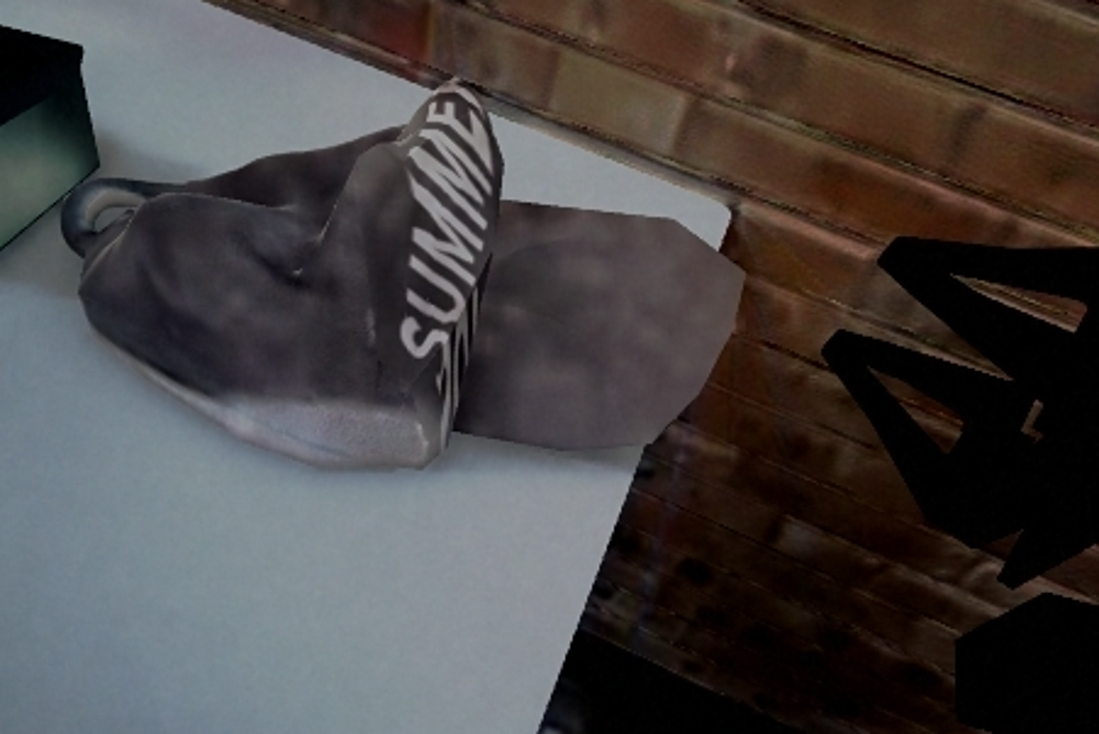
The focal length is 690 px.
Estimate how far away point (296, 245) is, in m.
0.242
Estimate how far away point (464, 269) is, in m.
0.229
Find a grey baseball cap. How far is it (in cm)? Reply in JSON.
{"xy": [354, 259], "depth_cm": 21.3}
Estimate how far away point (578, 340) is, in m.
0.279
